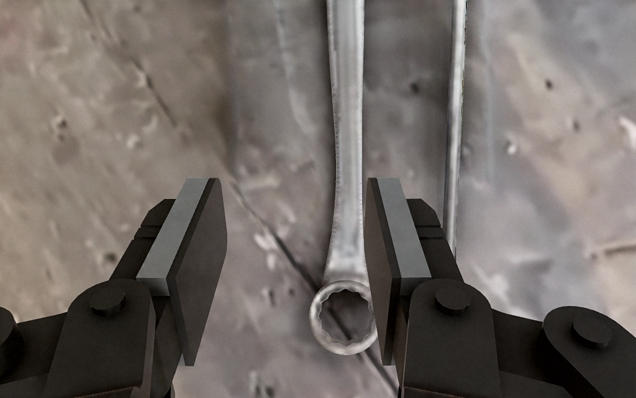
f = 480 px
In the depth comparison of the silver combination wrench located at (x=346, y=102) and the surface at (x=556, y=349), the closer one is the surface at (x=556, y=349).
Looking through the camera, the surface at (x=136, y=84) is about 20 centimeters away.
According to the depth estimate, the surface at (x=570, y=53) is 20 centimeters from the camera.
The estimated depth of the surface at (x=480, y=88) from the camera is 20 centimeters.
